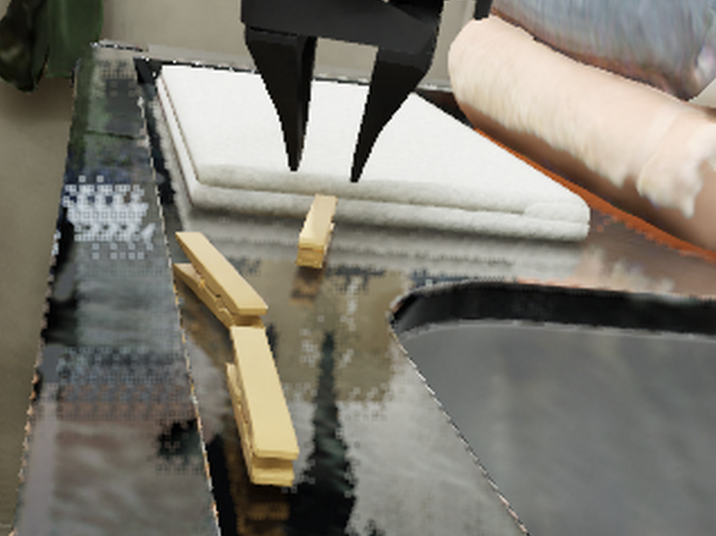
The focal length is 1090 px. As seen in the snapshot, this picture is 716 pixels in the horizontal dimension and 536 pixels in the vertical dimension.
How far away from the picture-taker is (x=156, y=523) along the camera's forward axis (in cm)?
20.9

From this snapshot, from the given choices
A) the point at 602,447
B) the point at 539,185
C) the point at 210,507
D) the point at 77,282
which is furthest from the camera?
the point at 539,185

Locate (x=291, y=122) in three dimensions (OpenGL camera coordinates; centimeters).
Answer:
(-2.7, 5.7, -44.7)

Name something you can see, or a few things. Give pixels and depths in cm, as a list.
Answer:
- clothespin [273, 429]: 27.3 cm

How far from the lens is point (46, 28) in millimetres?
1496

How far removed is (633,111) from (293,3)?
29.8 centimetres

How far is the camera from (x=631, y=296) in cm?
50.4

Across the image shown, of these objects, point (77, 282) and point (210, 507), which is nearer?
point (210, 507)

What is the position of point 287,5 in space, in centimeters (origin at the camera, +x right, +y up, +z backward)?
(-2.6, 9.2, -40.4)

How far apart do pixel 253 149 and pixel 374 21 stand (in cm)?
17.7

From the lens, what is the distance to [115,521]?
0.679 feet

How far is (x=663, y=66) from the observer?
2.100 feet

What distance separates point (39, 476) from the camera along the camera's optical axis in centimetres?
21.9

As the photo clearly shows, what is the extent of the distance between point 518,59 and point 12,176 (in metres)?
1.067

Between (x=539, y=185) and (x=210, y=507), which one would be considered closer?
(x=210, y=507)

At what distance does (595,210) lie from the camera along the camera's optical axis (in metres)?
0.663

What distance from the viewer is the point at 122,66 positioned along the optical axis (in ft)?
2.669

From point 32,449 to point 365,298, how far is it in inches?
8.70
